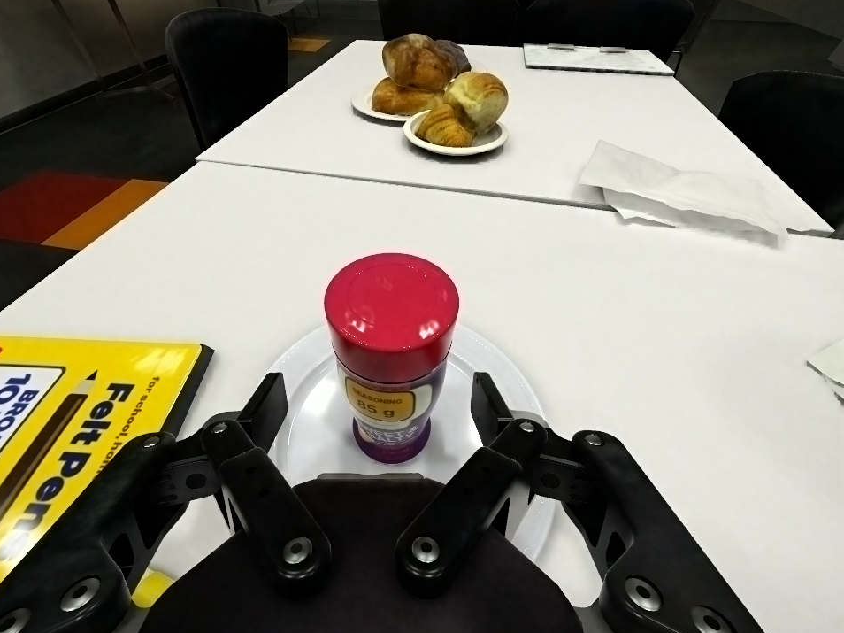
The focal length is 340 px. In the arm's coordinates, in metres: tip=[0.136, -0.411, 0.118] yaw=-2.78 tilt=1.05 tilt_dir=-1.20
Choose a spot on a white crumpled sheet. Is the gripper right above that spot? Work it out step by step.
White crumpled sheet: at (658, 192)
Going straight down, the gripper lands at: (382, 423)
Offset right in the image ≈ 0.310 m
Offset up in the image ≈ 0.273 m
Image right, in the arm's axes = (cos(yaw), sin(yaw)) = (cos(-2.78), sin(-2.78)) = (-0.935, -0.354)
Image up, in the arm's axes = (-sin(yaw), cos(yaw)) = (0.354, -0.935)
Move = offset right × image right + offset up × image up = 0.310 × (-0.935, -0.354) + 0.273 × (0.354, -0.935) = (-0.193, -0.365) m
Target = tip + move = (0.136, -0.411) + (-0.193, -0.365) = (-0.057, -0.776) m
Distance to move = √((-0.193)² + (-0.365)²) = 0.413 m
Lined up (within 0.02 m)? 0.413 ≥ 0.02, so no
